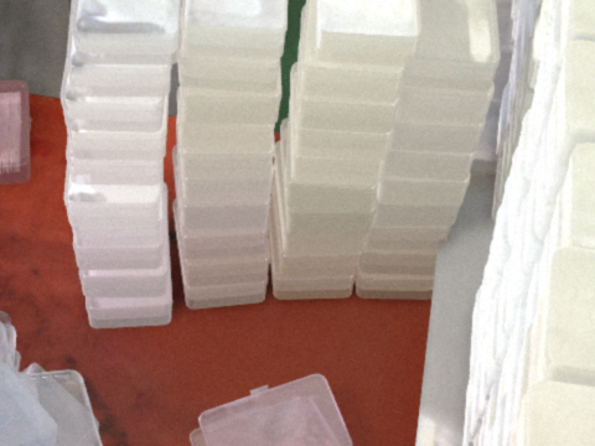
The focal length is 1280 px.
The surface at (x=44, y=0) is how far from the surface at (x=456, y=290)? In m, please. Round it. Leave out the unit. 0.80
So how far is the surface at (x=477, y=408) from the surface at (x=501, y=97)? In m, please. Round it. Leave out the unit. 0.32
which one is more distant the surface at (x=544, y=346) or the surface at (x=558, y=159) surface at (x=558, y=159)
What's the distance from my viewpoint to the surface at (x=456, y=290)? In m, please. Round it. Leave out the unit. 0.85
